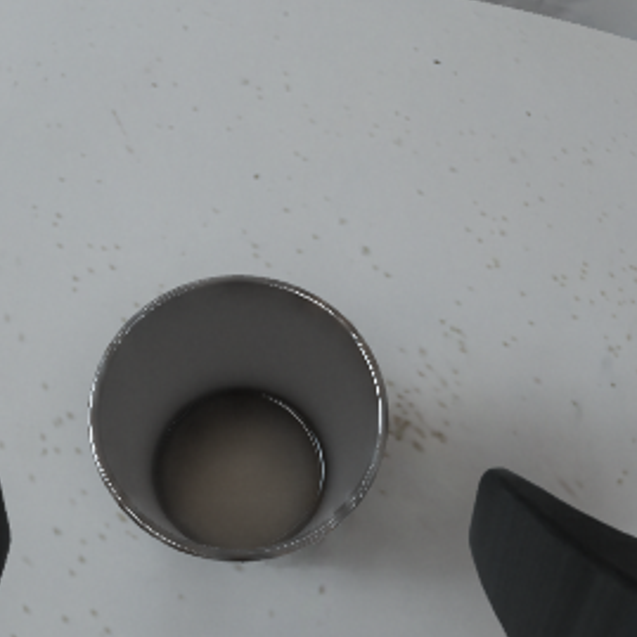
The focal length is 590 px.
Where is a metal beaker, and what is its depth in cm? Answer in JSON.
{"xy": [233, 382], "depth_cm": 20.9}
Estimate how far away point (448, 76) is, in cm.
30.5
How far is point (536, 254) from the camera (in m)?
0.246
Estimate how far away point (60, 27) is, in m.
0.327
